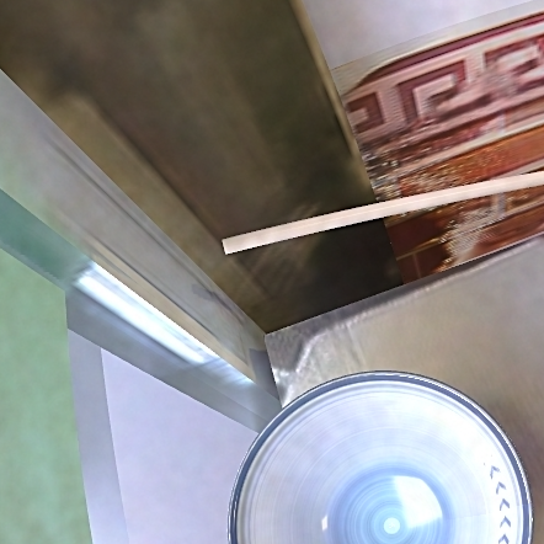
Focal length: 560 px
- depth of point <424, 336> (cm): 48
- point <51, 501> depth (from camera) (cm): 24
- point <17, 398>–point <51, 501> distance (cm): 5
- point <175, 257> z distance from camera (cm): 47
